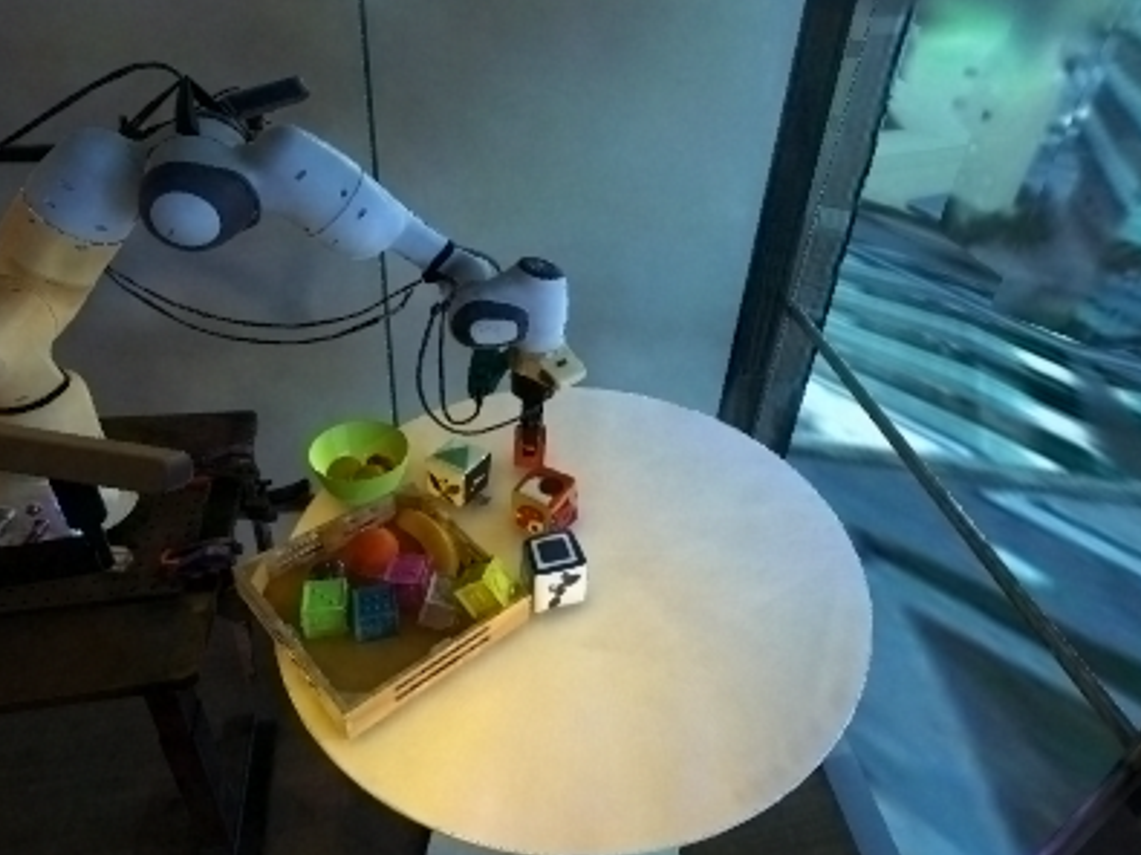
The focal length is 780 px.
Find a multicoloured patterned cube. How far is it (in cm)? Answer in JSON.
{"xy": [544, 492], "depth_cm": 122.9}
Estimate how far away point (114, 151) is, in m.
0.89
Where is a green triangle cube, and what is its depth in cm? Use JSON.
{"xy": [446, 480], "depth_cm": 126.2}
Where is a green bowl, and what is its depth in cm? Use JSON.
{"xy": [324, 449], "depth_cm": 127.9}
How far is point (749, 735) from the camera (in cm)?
103.1
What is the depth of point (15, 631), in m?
1.05
